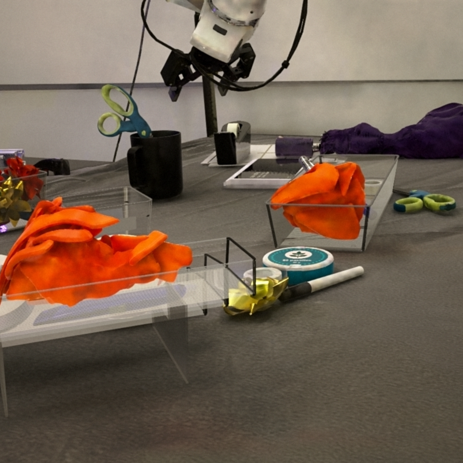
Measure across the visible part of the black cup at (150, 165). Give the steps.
Real size: about 9.3 cm
Endpoints: (127, 166), (182, 164)
Size in the image = sqrt((182 - 127)^2 + (166 - 164)^2) = 55 px
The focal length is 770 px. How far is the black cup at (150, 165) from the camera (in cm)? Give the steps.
Distance = focal length * real size / size in the image = 770 * 9.3 / 55 = 130.2 cm
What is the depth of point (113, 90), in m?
2.099
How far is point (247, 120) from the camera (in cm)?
191.4
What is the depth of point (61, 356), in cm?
68.1
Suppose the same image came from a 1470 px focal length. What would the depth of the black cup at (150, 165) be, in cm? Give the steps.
Distance = focal length * real size / size in the image = 1470 * 9.3 / 55 = 248.6 cm
